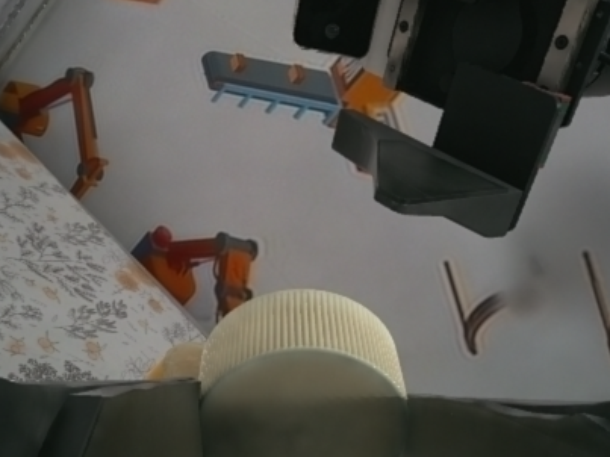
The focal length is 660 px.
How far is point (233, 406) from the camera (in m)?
0.09
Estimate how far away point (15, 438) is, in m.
0.04
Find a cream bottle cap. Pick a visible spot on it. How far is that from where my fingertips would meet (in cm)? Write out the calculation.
Where the fingertips would meet: pixel (299, 374), depth ≈ 10.1 cm
Cream bottle cap: pixel (292, 404), depth ≈ 8.9 cm
Ahead = object depth − fingertip depth = 8.9 − 10.1 = -1.2 cm
Right of the fingertips ≈ -0.1 cm
Down from the fingertips ≈ 0.2 cm
Total distance = √(ahead² + right² + down²) = √((-1.2)² + (-0.1)² + 0.2²) = 1.2 cm
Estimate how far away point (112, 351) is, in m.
0.56
